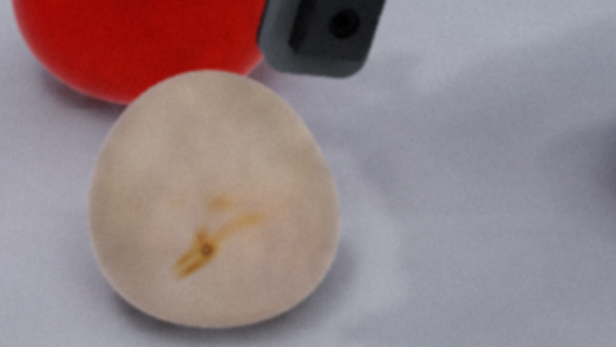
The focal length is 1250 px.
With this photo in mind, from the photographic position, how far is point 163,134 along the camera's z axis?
290 mm

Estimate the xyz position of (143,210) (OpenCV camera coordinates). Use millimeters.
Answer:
(-38, 9, 291)

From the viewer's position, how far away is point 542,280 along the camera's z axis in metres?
0.325

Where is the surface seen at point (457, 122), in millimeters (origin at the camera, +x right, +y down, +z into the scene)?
(47, -16, 390)

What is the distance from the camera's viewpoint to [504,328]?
310 millimetres

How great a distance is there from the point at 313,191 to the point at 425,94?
115 millimetres

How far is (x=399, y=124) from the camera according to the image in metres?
0.390

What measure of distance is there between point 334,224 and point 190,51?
95mm

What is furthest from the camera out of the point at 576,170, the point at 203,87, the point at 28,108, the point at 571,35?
the point at 571,35

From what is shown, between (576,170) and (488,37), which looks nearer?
(576,170)

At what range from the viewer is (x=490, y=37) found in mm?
436

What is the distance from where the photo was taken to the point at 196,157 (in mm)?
288

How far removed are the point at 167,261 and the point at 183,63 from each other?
102 millimetres

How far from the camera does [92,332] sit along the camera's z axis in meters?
0.314

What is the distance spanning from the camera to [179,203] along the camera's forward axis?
0.950 ft

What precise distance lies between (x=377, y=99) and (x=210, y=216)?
0.413ft

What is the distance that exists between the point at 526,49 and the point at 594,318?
5.56 inches

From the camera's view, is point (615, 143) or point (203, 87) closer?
point (203, 87)

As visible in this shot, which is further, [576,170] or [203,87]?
[576,170]

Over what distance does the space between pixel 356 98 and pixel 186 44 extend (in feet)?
0.199

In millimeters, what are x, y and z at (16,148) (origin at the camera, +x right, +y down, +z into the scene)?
(-88, -8, 385)

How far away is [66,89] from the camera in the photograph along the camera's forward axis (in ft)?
1.357

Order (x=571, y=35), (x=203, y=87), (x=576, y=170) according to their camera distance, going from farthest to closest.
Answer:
(x=571, y=35) > (x=576, y=170) > (x=203, y=87)
